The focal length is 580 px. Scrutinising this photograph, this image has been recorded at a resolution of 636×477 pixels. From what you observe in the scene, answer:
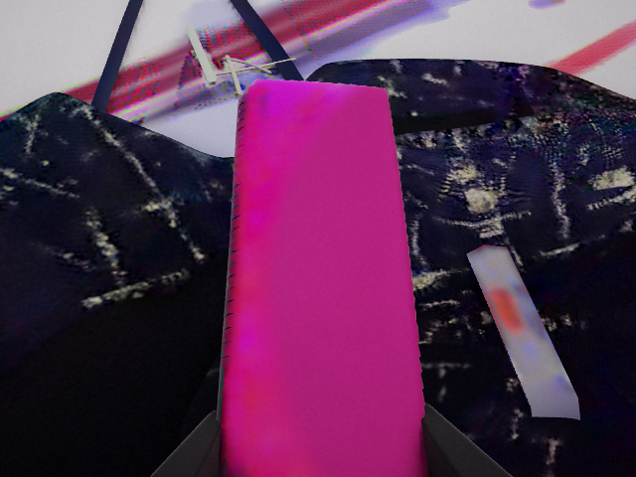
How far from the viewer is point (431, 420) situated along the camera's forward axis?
0.098m

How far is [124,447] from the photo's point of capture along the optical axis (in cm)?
17.2

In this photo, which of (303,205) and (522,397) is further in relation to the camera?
(522,397)

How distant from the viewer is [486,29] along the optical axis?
326 millimetres

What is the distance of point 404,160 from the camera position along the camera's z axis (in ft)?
0.751

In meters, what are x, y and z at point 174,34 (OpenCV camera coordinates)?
(-0.080, -0.114, 0.326)

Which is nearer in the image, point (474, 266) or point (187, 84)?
point (474, 266)

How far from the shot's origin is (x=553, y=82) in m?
0.282

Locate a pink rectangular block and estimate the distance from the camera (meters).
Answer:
(284, 394), 0.101 meters

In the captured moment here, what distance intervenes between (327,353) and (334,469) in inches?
0.81

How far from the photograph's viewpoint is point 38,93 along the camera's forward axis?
296 millimetres

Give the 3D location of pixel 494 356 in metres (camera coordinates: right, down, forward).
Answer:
(0.053, 0.036, 0.176)

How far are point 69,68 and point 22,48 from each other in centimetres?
3.5

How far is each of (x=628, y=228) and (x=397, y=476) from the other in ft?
0.520

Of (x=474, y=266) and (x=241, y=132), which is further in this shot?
(x=474, y=266)

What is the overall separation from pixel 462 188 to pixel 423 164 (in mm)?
19

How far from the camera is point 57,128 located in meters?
0.264

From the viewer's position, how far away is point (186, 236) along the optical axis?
22.1 centimetres
